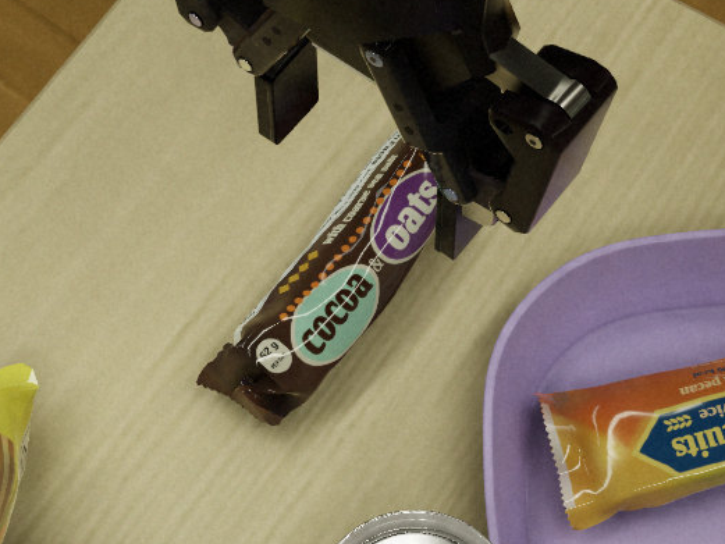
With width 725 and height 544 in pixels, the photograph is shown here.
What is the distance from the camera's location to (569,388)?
79.4cm

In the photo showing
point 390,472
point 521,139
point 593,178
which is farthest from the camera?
point 593,178

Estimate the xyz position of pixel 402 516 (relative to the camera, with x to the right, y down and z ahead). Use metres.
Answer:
(0.011, 0.066, 0.666)

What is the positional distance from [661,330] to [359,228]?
104mm

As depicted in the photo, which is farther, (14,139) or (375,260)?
(14,139)

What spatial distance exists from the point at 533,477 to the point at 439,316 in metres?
0.066

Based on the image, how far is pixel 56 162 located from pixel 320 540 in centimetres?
16.6

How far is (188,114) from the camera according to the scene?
84.9 centimetres

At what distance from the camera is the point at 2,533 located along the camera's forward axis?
740 millimetres

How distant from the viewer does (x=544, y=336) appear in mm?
789

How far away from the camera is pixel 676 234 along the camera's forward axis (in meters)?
0.789

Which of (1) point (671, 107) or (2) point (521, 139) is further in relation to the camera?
(1) point (671, 107)

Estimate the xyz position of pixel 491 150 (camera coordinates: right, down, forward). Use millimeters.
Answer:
(36, -34, 694)

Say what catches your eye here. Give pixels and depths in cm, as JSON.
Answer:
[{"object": "snack bar", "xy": [376, 241], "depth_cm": 78.9}, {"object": "orange granola bar", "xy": [665, 415], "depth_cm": 76.1}]

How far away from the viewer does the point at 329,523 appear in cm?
77.7

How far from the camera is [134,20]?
0.868 meters

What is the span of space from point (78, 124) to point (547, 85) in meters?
0.250

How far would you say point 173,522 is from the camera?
0.778 meters
